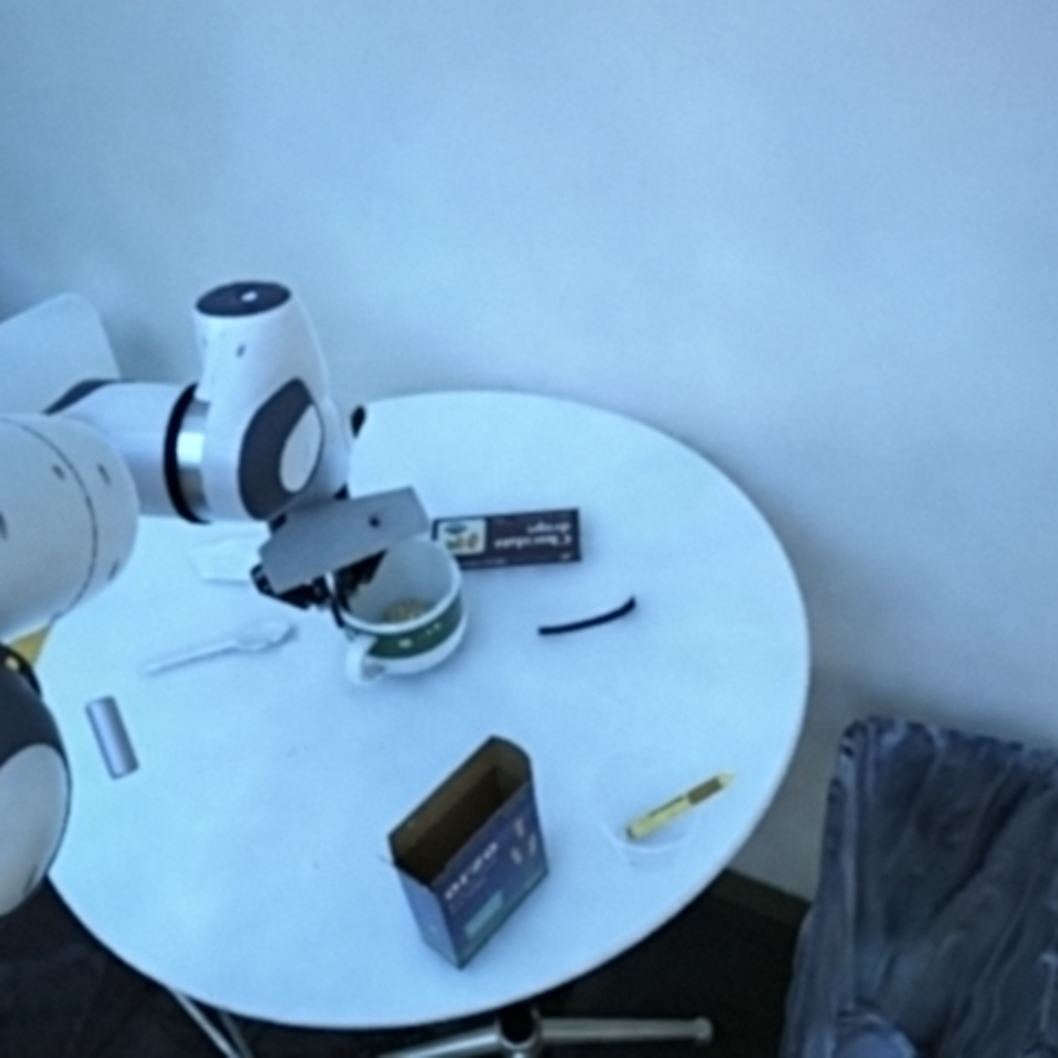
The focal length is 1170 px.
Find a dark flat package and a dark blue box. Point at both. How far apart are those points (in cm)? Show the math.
Dark flat package: at (563, 534), depth ≈ 119.8 cm
Dark blue box: at (481, 807), depth ≈ 89.7 cm
Difference in the image plane ≈ 21.9 cm
Depth difference = 119.8 - 89.7 = 30.1 cm
Total distance = sqrt(difference in the image plane^2 + depth difference^2) = sqrt(21.9^2 + 30.1^2) = 37.2 cm
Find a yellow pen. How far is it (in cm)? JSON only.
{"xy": [715, 787], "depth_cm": 88.2}
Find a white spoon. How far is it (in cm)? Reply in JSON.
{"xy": [245, 640], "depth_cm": 115.7}
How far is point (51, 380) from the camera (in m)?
1.629
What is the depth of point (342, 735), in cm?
107.0
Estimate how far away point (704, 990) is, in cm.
192.8
